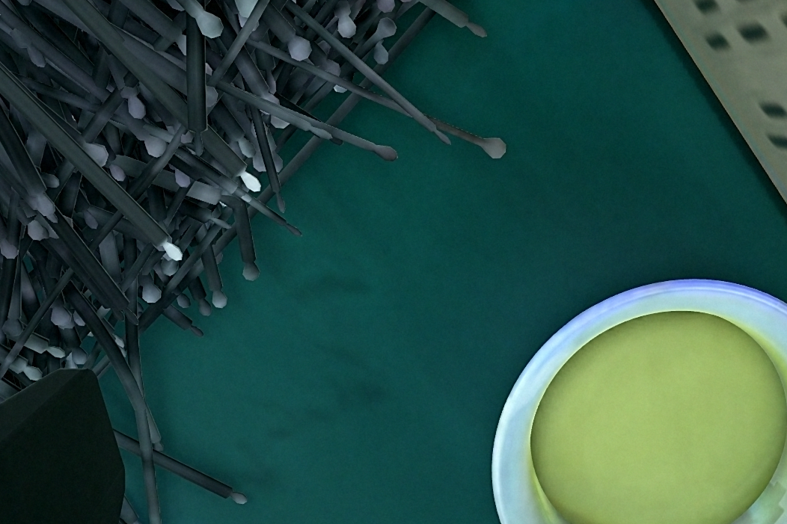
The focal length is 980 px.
**Question:** How far forward until the jaws are level with the spot at pixel <657, 469>?
a: 46 mm
b: 96 mm
c: 11 mm
d: 22 mm
**Answer:** a

**Question:** What advance is still needed to bring the fingertips level with the spot at pixel <72, 113>?
a: 58 mm
b: 113 mm
**Answer:** a

**Question:** For the spot at pixel <657, 469>, what's the left/right correction for the gripper?
a: left: 26 mm
b: right: 26 mm
**Answer:** b

